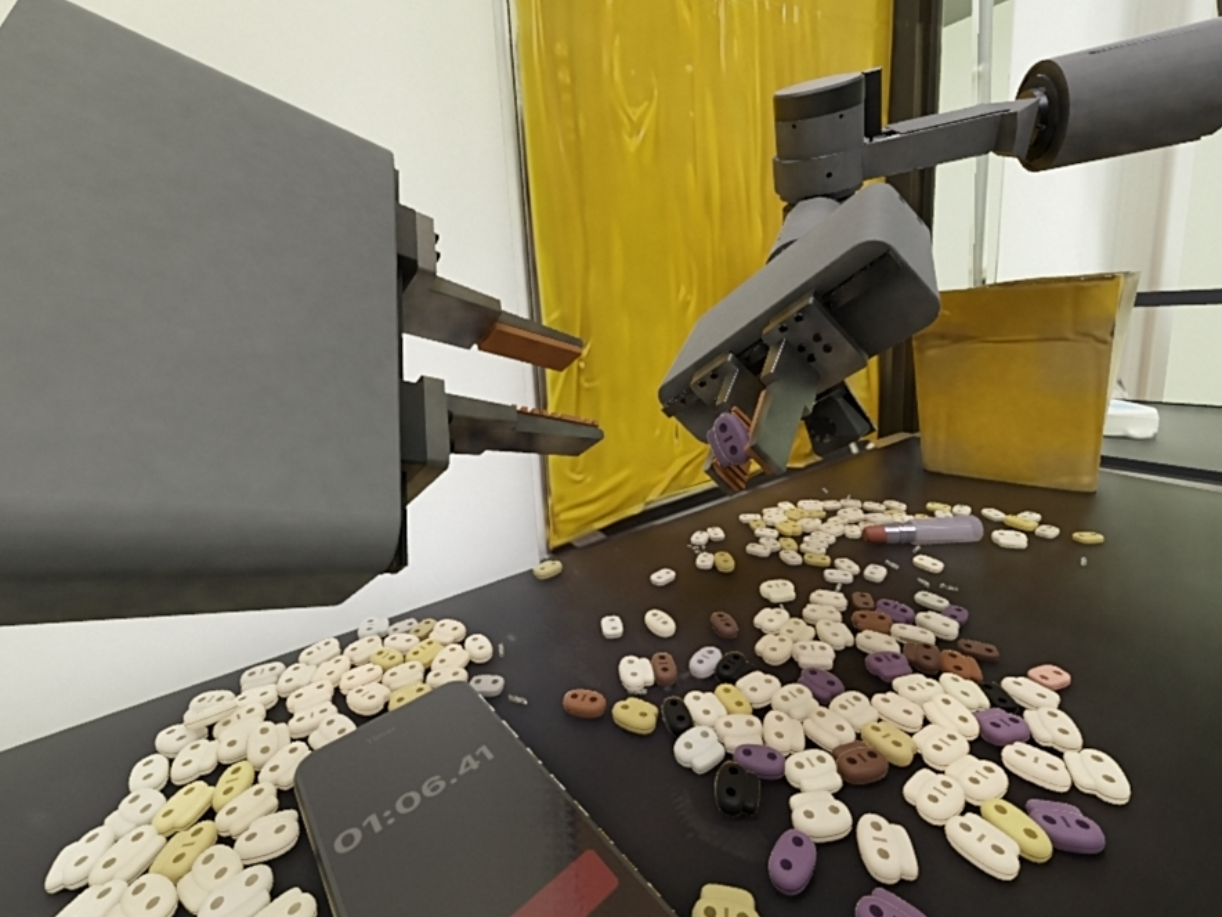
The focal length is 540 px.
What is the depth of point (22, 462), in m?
0.081
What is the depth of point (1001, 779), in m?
0.195
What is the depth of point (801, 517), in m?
0.431
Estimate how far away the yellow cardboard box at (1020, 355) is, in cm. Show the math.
Physical size ≈ 19.1 cm
Edge pixels: (1004, 481), (1030, 278)
Apparent size = sqrt((1030 - 1004)^2 + (481 - 278)^2) = 205 px
Distance from the camera = focal length * physical size / apparent size = 540 * 19.1 / 205 = 50.3 cm
